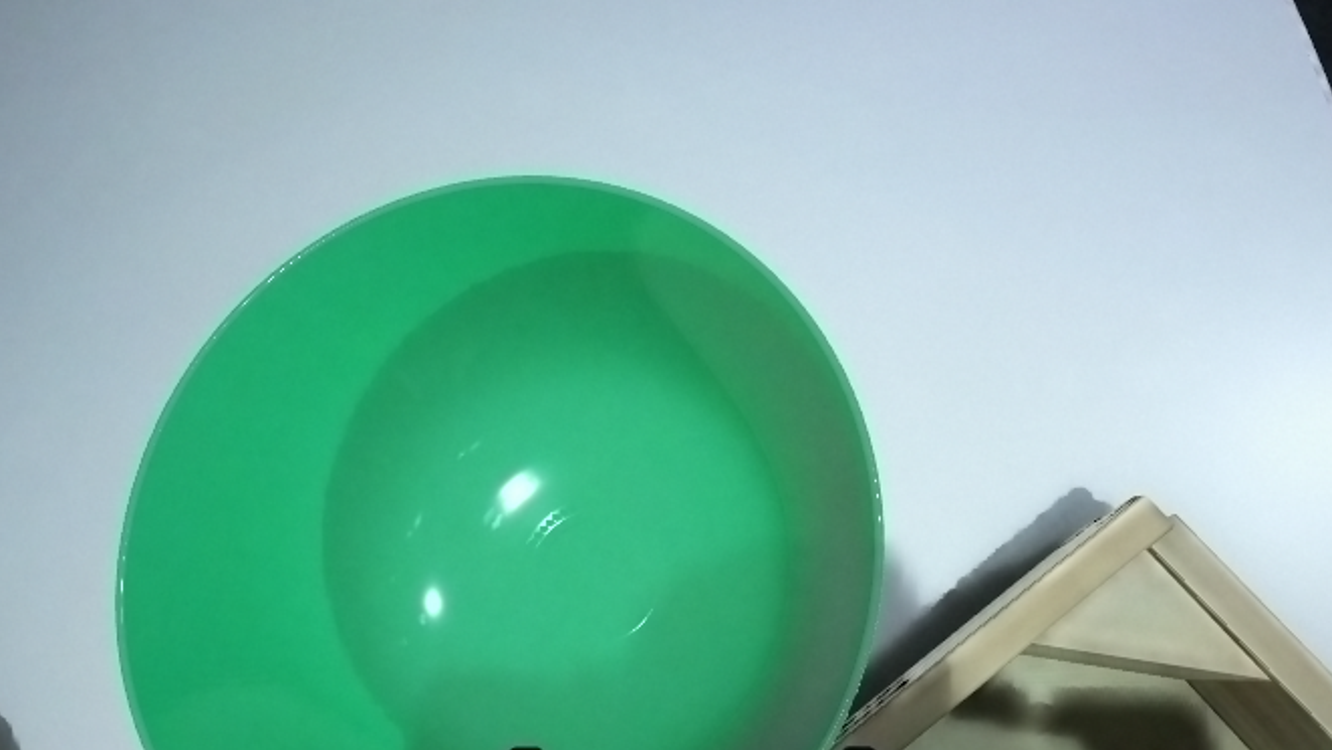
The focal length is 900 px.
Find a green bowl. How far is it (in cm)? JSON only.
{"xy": [603, 513], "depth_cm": 25.6}
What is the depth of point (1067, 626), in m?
0.183
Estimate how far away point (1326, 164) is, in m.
0.252
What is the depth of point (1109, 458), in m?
0.242
